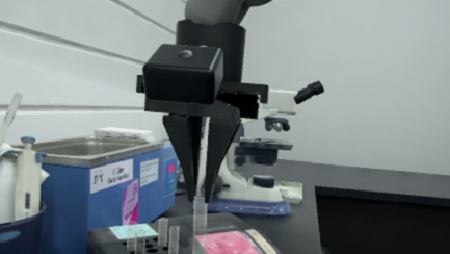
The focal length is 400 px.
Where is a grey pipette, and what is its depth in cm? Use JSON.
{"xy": [28, 180], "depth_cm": 53.9}
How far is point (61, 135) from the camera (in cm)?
118.2
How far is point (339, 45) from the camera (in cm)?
211.2
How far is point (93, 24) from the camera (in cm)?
128.9
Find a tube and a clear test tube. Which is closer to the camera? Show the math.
Tube: at (162, 232), depth ≈ 52.4 cm
Clear test tube: at (139, 236), depth ≈ 46.7 cm
Comparison: 46.7 < 52.4
Closer: clear test tube
